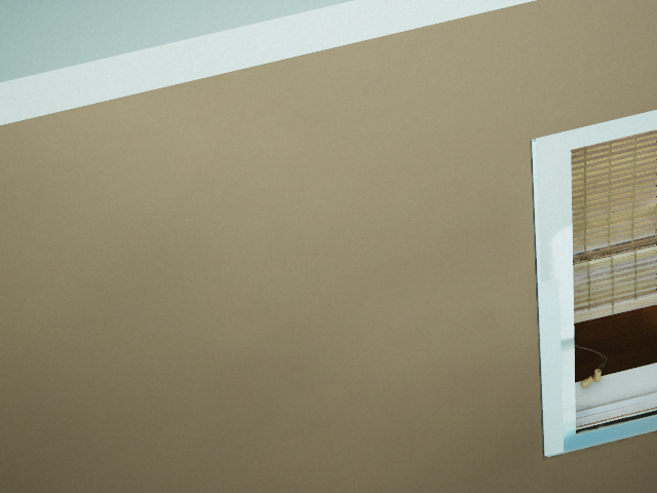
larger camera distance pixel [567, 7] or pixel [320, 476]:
pixel [320, 476]
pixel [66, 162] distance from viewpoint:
3.79 m
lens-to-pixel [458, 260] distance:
4.26 m
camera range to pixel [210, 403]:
4.44 m
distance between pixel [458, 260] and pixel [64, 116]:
0.93 m
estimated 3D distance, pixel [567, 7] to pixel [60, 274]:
1.05 m
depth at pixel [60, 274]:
4.02 m
